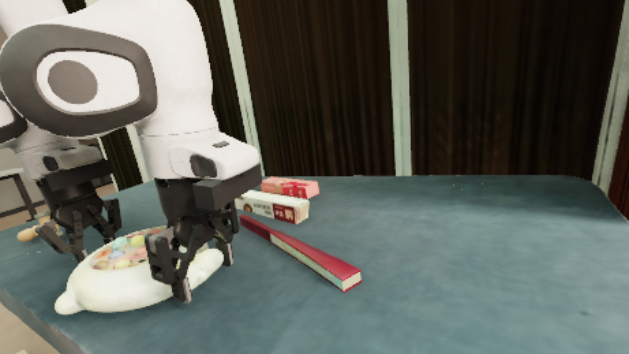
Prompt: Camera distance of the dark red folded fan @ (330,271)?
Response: I'd estimate 37.8 cm.

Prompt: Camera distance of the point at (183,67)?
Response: I'd estimate 27.5 cm.

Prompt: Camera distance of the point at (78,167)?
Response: I'd estimate 41.7 cm.

